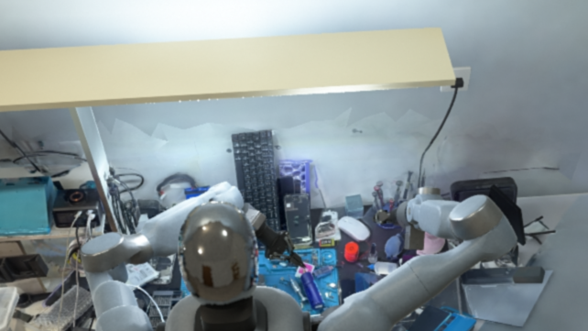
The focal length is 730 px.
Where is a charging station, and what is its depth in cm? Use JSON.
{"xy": [71, 203], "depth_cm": 190.8}
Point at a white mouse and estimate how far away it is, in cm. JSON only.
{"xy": [353, 225], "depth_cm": 222.1}
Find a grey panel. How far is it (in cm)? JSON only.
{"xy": [510, 297], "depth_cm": 208.7}
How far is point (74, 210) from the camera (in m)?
1.901
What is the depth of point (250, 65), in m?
1.719
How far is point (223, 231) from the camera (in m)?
1.158
